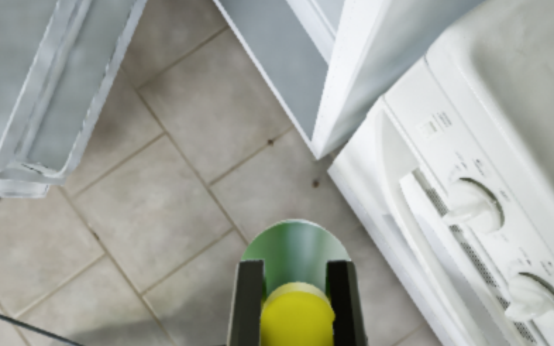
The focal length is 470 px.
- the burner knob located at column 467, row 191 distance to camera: 0.36 meters
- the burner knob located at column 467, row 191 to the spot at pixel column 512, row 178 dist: 0.04 meters
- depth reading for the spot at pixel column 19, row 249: 1.24 meters
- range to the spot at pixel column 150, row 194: 1.24 meters
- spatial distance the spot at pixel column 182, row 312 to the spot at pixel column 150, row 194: 0.32 meters
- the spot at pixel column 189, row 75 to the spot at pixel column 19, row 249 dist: 0.63 meters
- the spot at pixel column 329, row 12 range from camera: 0.91 meters
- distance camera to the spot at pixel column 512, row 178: 0.32 meters
